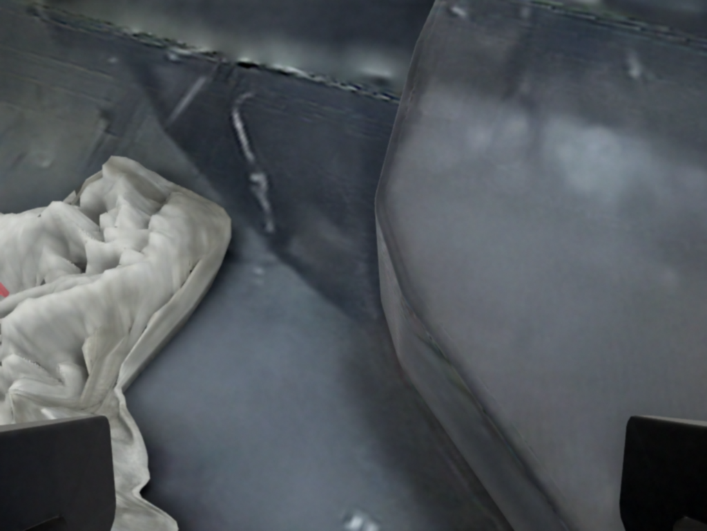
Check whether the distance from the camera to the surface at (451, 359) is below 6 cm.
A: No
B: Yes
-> A
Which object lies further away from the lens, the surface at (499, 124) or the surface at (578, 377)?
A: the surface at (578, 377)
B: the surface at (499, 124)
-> B
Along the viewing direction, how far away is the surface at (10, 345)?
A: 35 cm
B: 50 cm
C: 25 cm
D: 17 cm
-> D
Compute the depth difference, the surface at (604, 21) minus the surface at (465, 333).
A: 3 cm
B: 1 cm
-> A
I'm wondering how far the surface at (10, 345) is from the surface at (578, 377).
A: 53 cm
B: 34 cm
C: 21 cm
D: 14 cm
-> D
